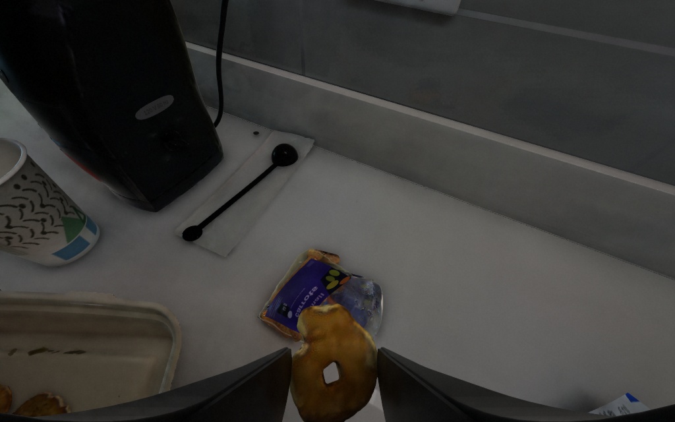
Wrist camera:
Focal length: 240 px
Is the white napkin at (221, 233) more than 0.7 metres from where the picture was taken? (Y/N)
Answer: N
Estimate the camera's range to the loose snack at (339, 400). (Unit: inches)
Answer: ~3.7 inches
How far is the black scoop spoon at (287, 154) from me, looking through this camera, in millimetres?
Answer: ~373 millimetres
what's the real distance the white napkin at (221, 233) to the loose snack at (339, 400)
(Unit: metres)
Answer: ~0.260 metres
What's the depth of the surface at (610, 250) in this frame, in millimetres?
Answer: ~311 millimetres
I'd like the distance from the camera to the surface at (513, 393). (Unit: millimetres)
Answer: ~220 millimetres
